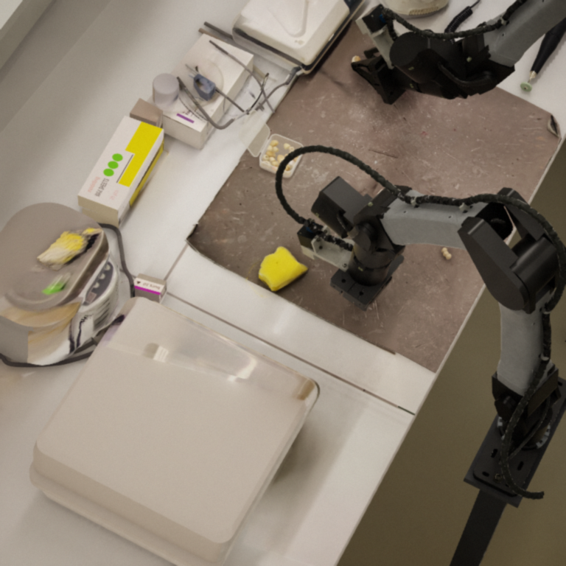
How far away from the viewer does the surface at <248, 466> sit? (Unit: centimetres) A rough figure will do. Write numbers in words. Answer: Two hundred thirty-five centimetres
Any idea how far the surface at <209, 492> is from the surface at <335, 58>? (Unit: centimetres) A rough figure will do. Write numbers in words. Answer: Eighty-three centimetres
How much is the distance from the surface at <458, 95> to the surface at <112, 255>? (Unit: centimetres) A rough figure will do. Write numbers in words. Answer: Fifty-eight centimetres
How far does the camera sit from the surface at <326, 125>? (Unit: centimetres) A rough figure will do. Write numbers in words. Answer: Two hundred seventy-seven centimetres
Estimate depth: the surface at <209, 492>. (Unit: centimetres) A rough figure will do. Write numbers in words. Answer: Two hundred thirty-three centimetres
